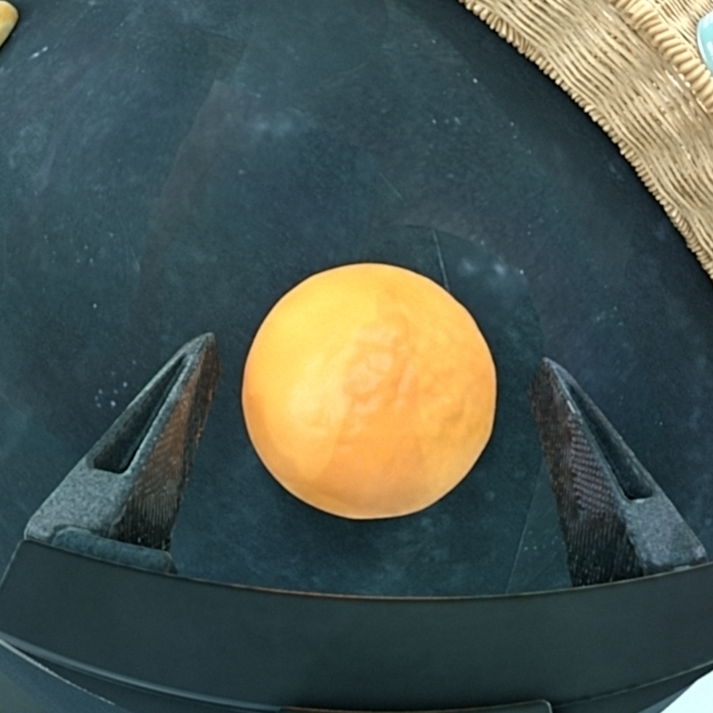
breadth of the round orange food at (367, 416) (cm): 6.1
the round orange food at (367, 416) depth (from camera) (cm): 9.1
